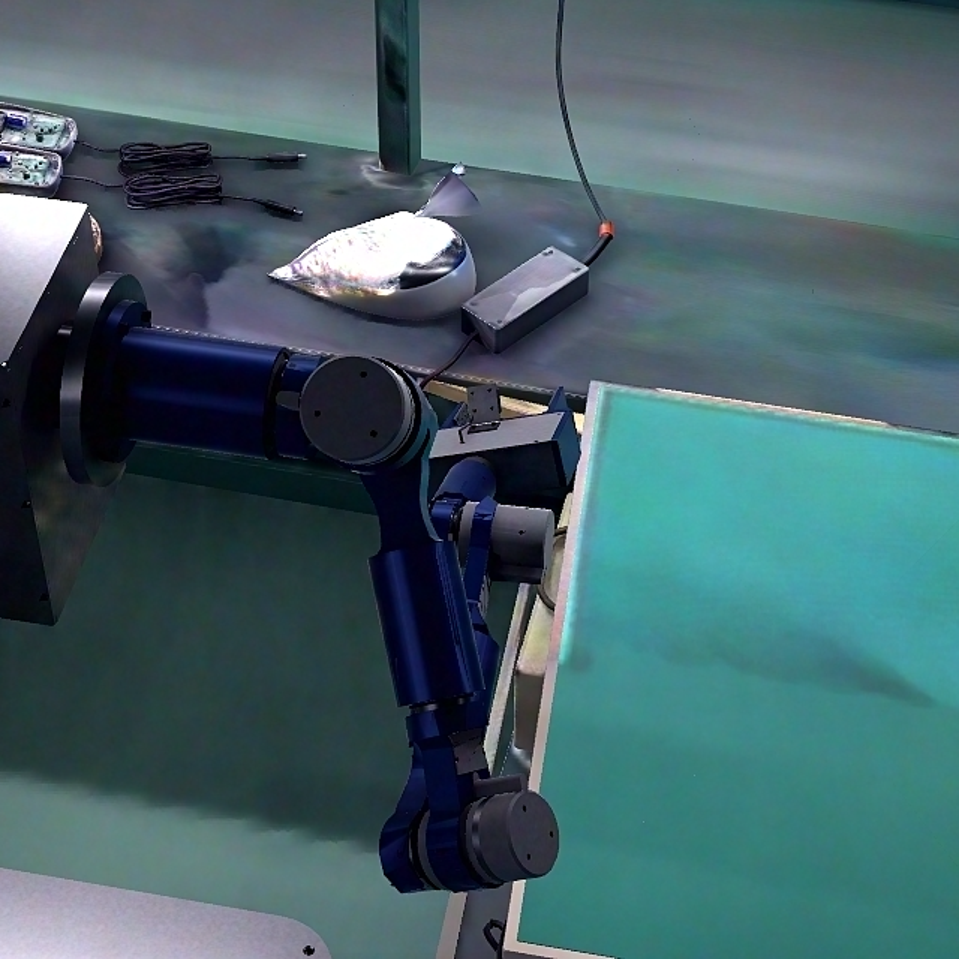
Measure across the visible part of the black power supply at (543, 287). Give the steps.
Physical span ~ 6.8 cm
Endpoints: (527, 262), (560, 311)
Span in pixels = sqrt((560 - 527)**2 + (311 - 262)**2) = 59 px
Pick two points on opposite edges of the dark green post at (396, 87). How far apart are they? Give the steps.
Physical span ~ 5.0 cm
Endpoints: (377, 87), (419, 87)
Span in pixels = 419 - 377 = 42 px
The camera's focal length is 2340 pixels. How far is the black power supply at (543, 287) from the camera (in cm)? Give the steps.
Distance = focal length * physical span / span in pixels = 2340 * 6.8 / 59 = 269.7 cm
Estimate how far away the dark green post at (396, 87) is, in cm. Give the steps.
Distance = focal length * physical span / span in pixels = 2340 * 5.0 / 42 = 278.6 cm
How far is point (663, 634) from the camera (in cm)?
223.0
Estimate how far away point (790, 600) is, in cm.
226.2
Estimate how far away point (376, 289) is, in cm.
259.4
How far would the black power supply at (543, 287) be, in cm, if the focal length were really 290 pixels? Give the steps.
Distance = focal length * physical span / span in pixels = 290 * 6.8 / 59 = 33.4 cm
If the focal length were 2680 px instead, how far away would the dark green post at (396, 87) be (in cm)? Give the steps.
Distance = focal length * physical span / span in pixels = 2680 * 5.0 / 42 = 319.0 cm
